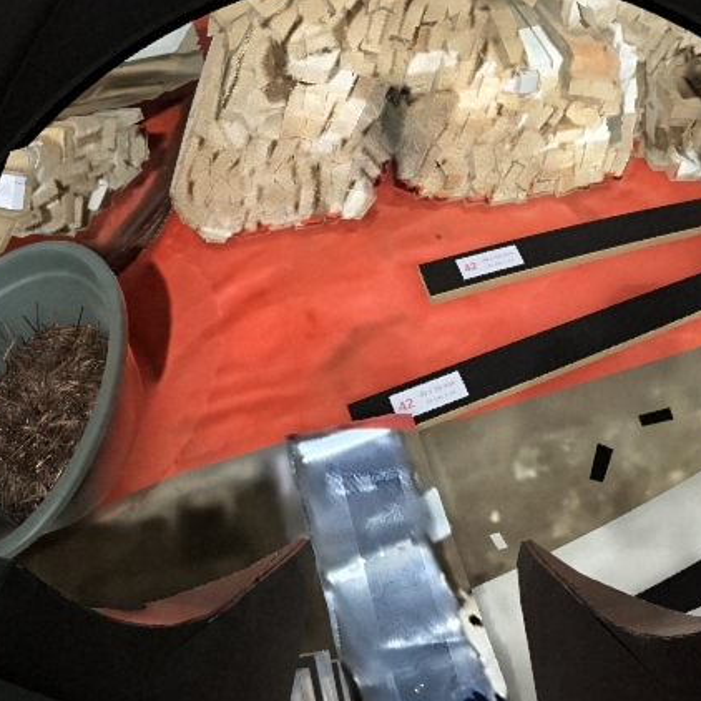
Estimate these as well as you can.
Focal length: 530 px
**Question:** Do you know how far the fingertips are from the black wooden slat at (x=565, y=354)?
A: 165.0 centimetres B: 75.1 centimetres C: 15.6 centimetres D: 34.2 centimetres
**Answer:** D

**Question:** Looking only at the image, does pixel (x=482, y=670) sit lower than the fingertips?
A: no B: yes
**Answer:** B

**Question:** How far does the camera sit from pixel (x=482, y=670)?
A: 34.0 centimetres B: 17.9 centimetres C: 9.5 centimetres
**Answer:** A

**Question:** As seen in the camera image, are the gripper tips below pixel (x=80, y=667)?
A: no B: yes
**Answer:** A

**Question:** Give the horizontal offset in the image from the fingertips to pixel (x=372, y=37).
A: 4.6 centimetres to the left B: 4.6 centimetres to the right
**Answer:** A

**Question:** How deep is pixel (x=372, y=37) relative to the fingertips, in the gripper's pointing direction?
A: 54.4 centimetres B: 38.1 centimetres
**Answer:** B

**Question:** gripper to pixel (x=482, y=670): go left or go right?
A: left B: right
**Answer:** B

